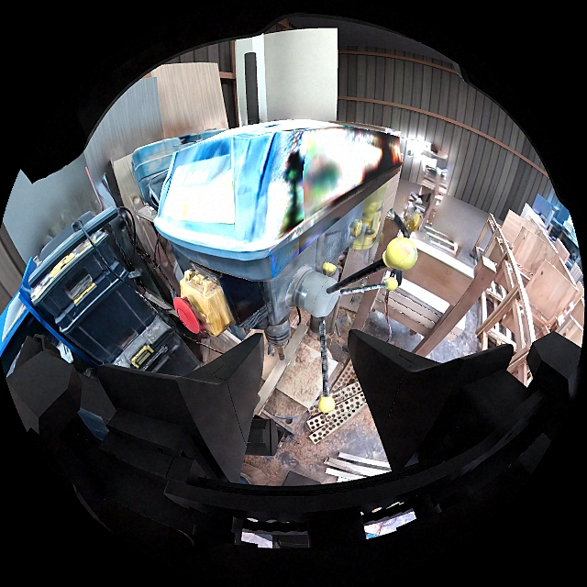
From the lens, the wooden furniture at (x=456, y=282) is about 437mm away.
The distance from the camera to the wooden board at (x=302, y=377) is 494mm.
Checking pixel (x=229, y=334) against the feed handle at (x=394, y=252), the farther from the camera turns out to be pixel (x=229, y=334).
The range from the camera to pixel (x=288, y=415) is 452mm.
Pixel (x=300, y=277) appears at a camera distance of 280mm.
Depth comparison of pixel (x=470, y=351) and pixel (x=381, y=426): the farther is pixel (x=470, y=351).
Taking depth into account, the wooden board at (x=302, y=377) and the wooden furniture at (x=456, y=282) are 486mm apart.
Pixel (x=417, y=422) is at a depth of 46mm.
